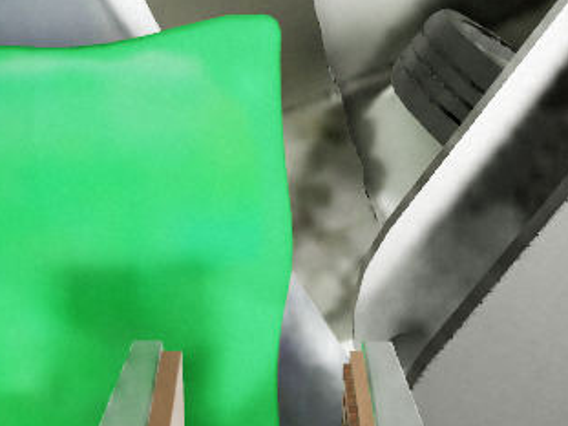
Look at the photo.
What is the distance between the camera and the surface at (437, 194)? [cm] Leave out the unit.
39.7
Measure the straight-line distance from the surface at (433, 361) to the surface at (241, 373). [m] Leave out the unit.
0.114
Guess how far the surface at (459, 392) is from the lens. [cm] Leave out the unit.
31.6
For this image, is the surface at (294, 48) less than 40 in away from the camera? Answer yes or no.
yes
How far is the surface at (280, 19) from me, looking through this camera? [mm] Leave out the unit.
654
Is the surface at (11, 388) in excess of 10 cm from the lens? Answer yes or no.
yes
